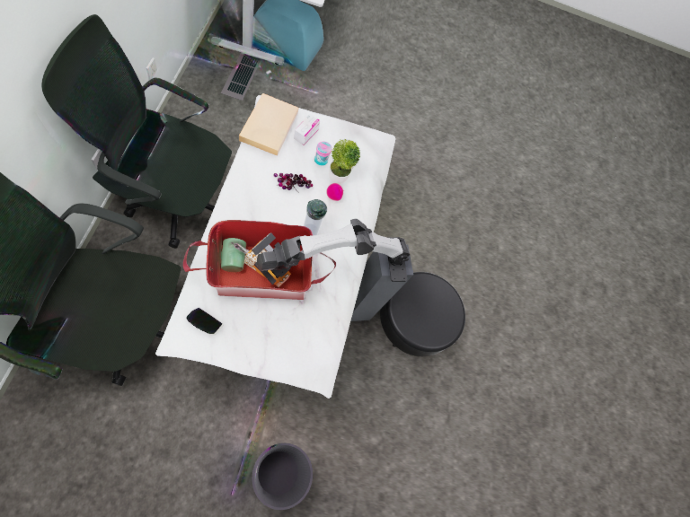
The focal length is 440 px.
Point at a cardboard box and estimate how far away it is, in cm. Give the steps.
Location: (265, 121)
Opposite edges: (250, 115), (288, 133)
Apparent size = √((288 - 250)² + (133 - 115)²) = 42 px
True size ≈ 18.3 cm
Depth = focal length · true size / apparent size = 440 · 18.3 / 42 = 191.7 cm
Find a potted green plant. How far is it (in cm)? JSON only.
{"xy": [341, 167], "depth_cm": 182.6}
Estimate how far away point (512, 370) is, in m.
2.565
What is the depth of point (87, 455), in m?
1.970
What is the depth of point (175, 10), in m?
2.545
